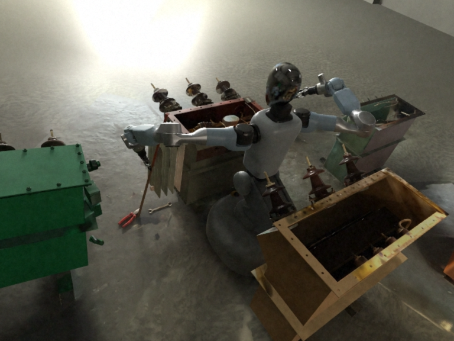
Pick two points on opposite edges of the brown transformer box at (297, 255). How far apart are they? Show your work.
Physical size ≈ 101.6 cm
Edge pixels: (250, 307), (376, 172)
Size in the image = √((376 − 250)² + (307 − 172)²) = 185 px
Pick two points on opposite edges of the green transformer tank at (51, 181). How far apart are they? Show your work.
Physical size ≈ 77.5 cm
Edge pixels: (51, 129), (51, 275)
Size in the image = 275 − 129 = 146 px
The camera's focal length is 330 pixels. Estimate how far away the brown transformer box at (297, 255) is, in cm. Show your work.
Depth = focal length × physical size / size in the image = 330 × 101.6 / 185 = 181.2 cm
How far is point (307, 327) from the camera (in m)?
1.498
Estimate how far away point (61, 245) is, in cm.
164.2
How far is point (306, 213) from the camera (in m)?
1.469
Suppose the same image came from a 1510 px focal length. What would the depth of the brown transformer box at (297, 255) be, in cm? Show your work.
Depth = focal length × physical size / size in the image = 1510 × 101.6 / 185 = 829.3 cm
